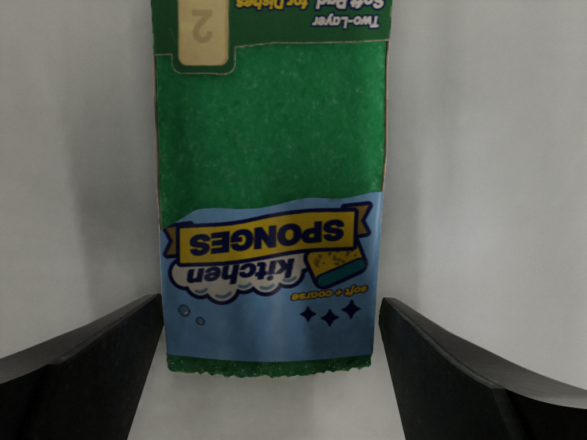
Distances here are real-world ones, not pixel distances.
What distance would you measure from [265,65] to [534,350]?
0.173m

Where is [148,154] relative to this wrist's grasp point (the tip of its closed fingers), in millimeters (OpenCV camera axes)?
(-53, -53, 18)

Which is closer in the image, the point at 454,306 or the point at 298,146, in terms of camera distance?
the point at 298,146

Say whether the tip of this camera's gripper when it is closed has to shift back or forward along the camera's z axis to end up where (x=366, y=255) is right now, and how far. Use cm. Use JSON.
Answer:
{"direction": "back", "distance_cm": 2.0}

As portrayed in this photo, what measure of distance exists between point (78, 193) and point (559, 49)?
0.208 meters

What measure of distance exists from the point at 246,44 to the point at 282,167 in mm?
36

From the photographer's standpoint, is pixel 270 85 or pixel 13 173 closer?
pixel 270 85

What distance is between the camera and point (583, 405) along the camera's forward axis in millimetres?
57

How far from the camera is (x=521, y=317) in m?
0.173

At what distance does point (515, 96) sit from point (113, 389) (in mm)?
181

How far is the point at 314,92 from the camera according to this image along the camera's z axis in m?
0.111

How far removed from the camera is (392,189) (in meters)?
0.162

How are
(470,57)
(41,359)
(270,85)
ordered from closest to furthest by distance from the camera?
(41,359) → (270,85) → (470,57)

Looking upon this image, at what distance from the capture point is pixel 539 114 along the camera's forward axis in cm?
15.9

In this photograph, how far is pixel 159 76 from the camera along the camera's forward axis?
110 mm

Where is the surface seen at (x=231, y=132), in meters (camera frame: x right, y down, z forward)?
(-0.018, -0.026, 0.111)

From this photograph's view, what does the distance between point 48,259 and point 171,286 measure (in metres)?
0.081

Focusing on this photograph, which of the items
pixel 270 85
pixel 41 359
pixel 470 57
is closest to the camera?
pixel 41 359

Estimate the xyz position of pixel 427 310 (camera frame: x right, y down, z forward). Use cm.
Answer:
(6.1, 4.1, 17.1)

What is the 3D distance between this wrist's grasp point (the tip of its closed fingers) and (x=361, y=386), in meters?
0.075

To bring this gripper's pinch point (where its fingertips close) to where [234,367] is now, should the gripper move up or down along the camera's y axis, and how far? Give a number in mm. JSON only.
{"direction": "down", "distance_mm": 21}

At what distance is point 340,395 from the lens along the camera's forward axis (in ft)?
0.577

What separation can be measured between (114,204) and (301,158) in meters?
0.092

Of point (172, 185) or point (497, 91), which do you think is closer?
point (172, 185)

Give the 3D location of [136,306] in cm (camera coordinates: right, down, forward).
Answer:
(-5.0, 2.8, 12.2)

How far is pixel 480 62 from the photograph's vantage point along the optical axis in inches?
6.10

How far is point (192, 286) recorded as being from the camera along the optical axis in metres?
0.116
